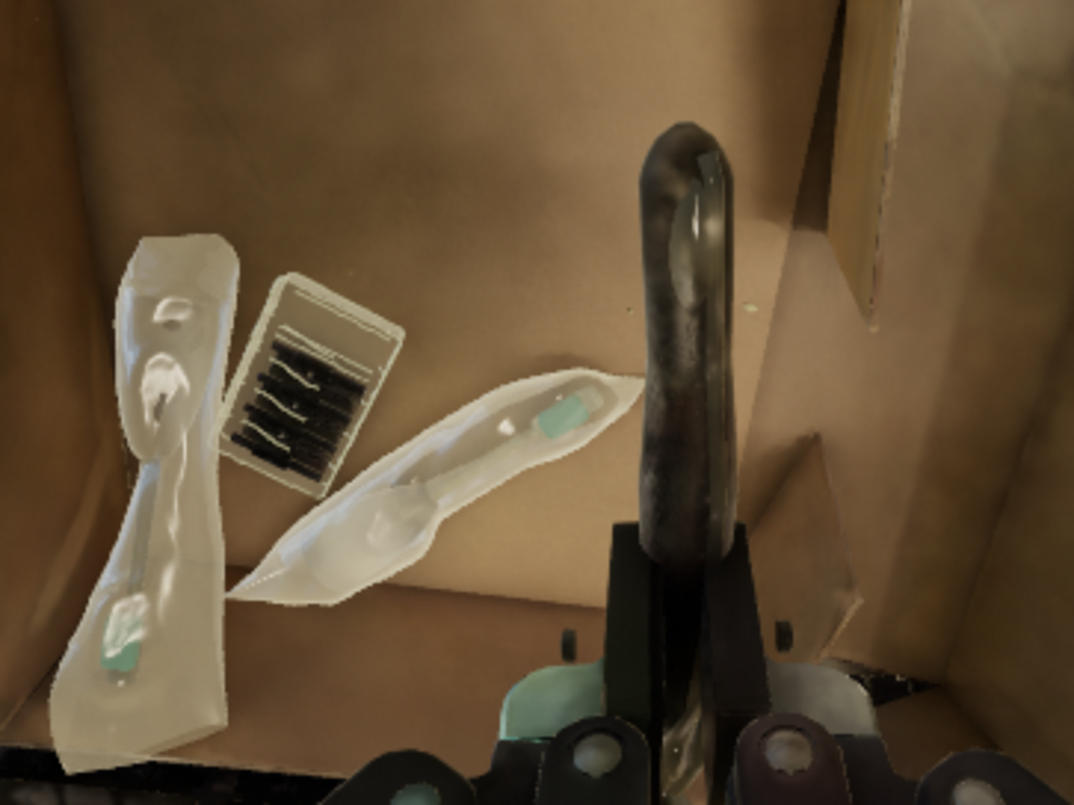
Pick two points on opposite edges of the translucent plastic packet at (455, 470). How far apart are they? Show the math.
Real size ≈ 15.4 cm
Opposite edges: (267, 600), (597, 373)
Apparent size = √((597 - 267)² + (600 - 373)²) = 401 px
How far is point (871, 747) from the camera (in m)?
0.111
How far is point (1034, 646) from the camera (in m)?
0.361
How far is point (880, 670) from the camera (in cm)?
41.2
